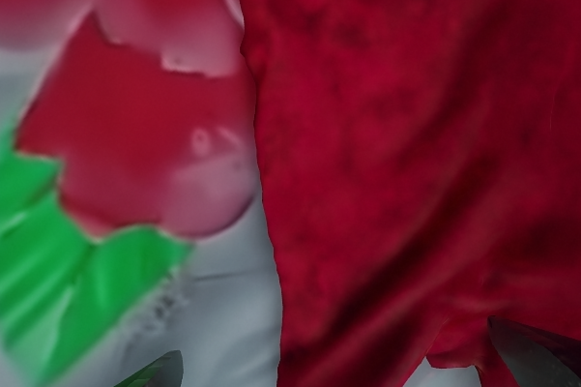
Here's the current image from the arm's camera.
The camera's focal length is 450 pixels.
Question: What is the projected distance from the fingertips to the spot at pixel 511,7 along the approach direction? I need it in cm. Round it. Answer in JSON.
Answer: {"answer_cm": 3}

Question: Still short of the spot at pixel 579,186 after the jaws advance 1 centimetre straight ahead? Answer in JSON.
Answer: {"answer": true}

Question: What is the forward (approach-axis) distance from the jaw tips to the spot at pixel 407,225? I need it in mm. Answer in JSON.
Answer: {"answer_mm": 13}

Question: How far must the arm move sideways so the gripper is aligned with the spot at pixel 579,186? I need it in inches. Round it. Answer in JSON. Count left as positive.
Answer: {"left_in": -4}

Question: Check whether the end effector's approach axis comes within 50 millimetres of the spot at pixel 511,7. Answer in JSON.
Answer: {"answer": false}

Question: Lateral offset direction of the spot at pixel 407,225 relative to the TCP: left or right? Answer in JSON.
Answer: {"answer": "right"}

